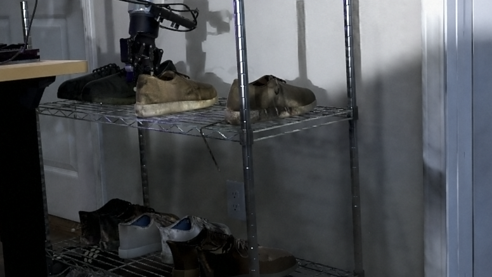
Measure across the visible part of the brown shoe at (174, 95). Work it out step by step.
Real size ≈ 11.1 cm
Opposite edges: (171, 71), (177, 112)
Apparent size = √((177 − 171)² + (112 − 71)²) = 41 px
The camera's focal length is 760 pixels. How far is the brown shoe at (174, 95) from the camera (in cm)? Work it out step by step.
Depth = focal length × real size / apparent size = 760 × 11.1 / 41 = 205.8 cm
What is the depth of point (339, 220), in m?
2.064
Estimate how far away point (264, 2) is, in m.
2.143
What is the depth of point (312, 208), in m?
2.120
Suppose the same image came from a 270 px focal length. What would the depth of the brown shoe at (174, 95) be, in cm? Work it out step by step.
Depth = focal length × real size / apparent size = 270 × 11.1 / 41 = 73.1 cm
